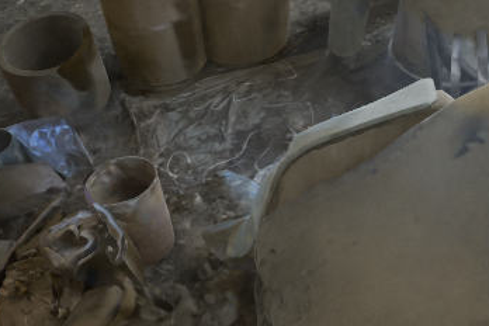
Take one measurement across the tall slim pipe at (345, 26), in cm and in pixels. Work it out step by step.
True span: about 9.6 cm
Endpoints: (329, 26), (365, 28)
Span in the image = sqrt((365 - 329)^2 + (28 - 26)^2) = 36 px
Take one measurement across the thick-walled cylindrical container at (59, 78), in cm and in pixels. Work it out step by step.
True span: about 33.0 cm
Endpoints: (29, 17), (83, 126)
Span in the image = sqrt((83 - 29)^2 + (126 - 17)^2) = 122 px
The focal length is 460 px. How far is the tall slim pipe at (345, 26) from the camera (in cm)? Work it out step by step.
Distance from the camera = focal length * true span / span in the image = 460 * 9.6 / 36 = 122.7 cm
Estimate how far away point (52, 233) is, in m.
0.82
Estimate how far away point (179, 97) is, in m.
1.36
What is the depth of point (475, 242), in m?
0.57
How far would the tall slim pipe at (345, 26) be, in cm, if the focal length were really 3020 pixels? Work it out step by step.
Distance from the camera = focal length * true span / span in the image = 3020 * 9.6 / 36 = 805.3 cm
